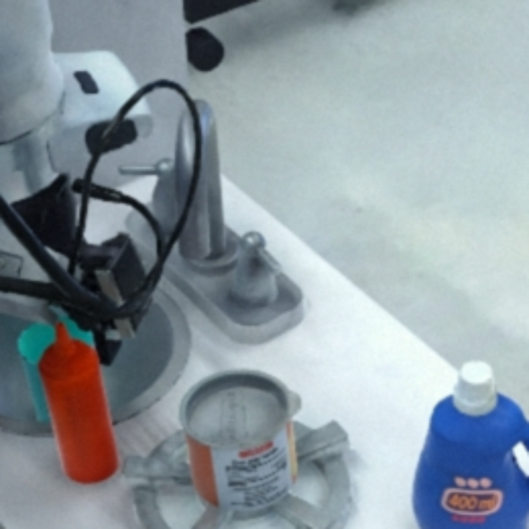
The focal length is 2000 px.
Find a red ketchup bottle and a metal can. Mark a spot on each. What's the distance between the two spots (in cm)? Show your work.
Red ketchup bottle: at (82, 460), depth: about 121.2 cm
Metal can: at (261, 477), depth: about 116.4 cm
Offset across the image: about 11.4 cm
Depth offset = 121.2 - 116.4 = 4.8 cm
Total distance = sqrt(offset across the image^2 + depth offset^2) = sqrt(11.4^2 + 4.8^2) = 12.4 cm
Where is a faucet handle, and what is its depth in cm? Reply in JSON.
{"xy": [261, 277], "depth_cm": 131.7}
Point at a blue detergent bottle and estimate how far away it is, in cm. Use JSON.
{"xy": [479, 462], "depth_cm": 114.2}
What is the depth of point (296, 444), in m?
1.22
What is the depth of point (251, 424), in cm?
117.1
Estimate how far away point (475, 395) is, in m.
1.12
